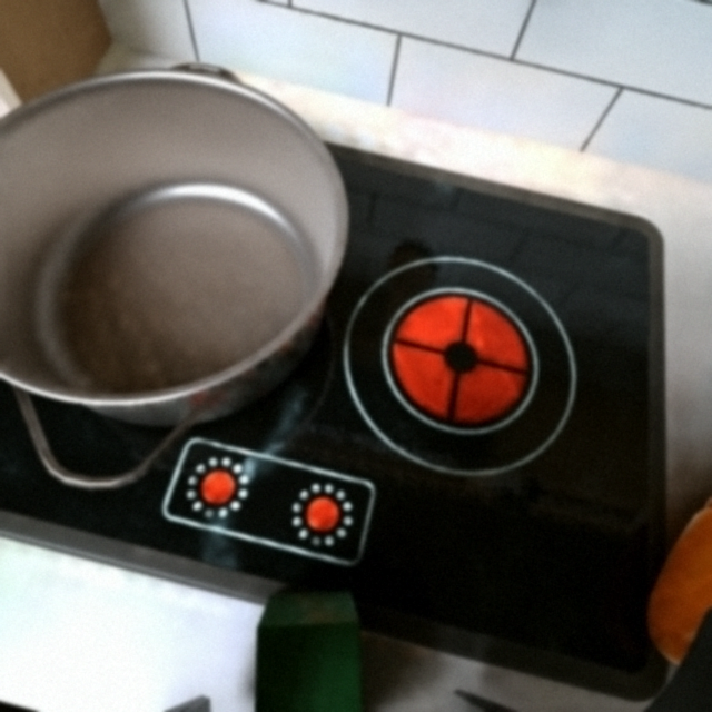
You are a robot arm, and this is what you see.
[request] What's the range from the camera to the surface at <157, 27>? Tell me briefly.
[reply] Maybe 9.5 inches.
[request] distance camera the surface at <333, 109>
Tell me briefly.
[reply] About 9.8 inches.
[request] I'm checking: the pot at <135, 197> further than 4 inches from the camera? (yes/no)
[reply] yes
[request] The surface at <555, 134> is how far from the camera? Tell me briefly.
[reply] Estimated at 9.6 inches.
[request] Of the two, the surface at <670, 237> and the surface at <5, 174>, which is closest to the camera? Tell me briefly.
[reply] Closer: the surface at <5, 174>
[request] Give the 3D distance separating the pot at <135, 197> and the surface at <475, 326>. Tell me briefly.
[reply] About 6.0 inches apart.
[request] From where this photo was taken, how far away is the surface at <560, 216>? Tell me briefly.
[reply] It's about 9.0 inches away.
